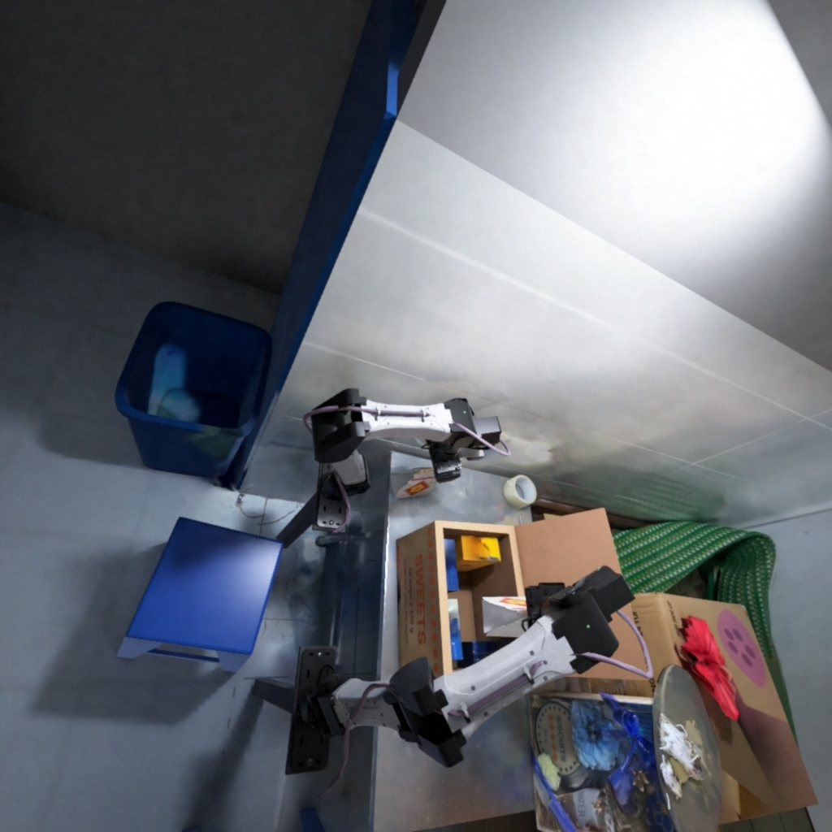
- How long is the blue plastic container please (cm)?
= 59
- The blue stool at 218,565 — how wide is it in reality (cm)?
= 27
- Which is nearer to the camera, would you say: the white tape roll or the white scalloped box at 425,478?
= white scalloped box
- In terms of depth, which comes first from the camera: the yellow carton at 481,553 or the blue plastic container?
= yellow carton
